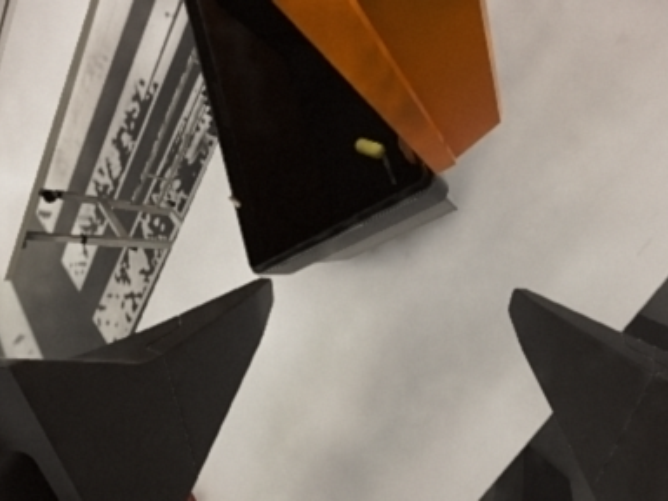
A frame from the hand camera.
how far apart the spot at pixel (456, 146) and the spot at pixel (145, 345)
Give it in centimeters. approx 15.0 centimeters
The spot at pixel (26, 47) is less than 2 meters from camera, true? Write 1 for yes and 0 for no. 1
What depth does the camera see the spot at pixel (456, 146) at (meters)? About 0.152 meters from the camera.
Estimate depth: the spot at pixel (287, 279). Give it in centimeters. Roughly 45.4 centimeters.
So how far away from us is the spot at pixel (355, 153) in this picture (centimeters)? It's about 39.5 centimeters away.
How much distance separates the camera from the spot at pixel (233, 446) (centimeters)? I'd say 49.8 centimeters.
